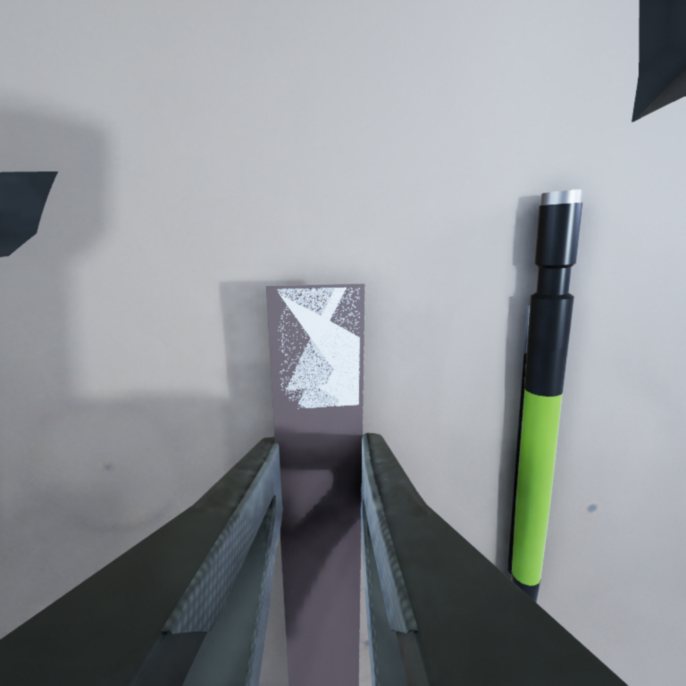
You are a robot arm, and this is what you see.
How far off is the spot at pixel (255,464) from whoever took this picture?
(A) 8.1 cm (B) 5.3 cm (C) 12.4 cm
A
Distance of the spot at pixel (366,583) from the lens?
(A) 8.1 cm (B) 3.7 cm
A
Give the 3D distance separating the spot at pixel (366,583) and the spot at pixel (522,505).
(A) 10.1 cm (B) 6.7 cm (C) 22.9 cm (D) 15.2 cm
B
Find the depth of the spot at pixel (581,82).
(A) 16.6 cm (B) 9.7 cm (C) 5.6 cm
B
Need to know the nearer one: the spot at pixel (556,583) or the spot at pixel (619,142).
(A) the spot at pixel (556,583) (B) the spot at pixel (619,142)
B
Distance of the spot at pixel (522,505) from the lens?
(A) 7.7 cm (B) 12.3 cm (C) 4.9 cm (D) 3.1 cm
B
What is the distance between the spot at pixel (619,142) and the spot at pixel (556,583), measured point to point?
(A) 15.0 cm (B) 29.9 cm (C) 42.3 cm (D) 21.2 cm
A
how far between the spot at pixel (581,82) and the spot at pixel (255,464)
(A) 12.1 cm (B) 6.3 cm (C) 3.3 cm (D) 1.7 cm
A
